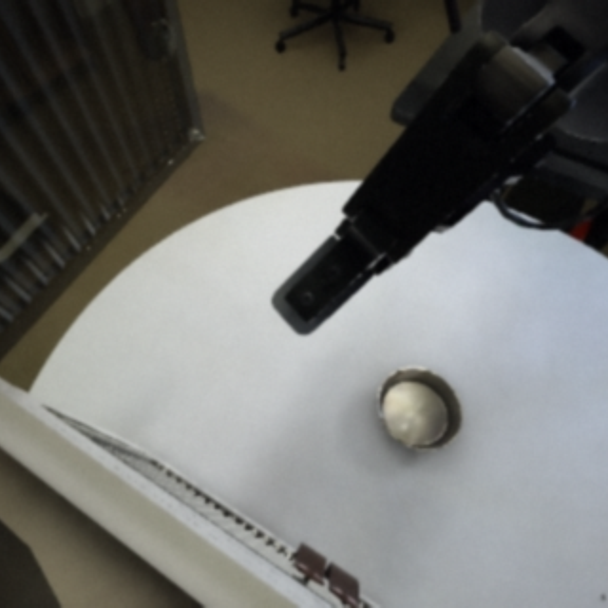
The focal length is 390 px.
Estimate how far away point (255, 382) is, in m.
0.498
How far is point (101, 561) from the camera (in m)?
0.175
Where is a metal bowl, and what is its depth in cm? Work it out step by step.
Pixel: (418, 405)
Edges: (378, 409), (461, 409)
Size in pixels = 461 − 378 = 83 px
Physical size ≈ 9.3 cm
Depth = focal length × physical size / size in pixels = 390 × 9.3 / 83 = 43.7 cm
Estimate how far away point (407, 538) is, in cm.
41.0
